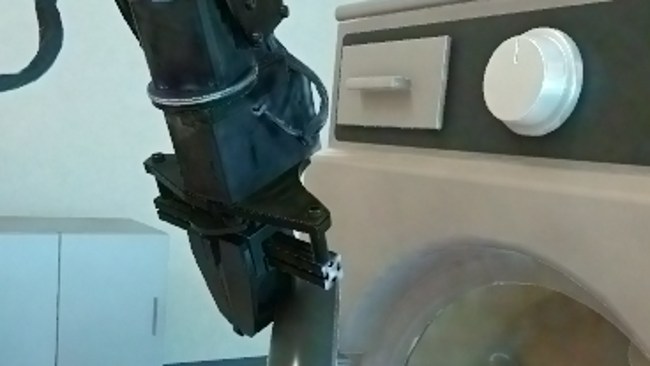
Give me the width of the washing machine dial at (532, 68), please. 4.6 centimetres
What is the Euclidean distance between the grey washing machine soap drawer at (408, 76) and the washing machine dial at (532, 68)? 10.8 centimetres
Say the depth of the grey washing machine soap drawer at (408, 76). 45.1 centimetres
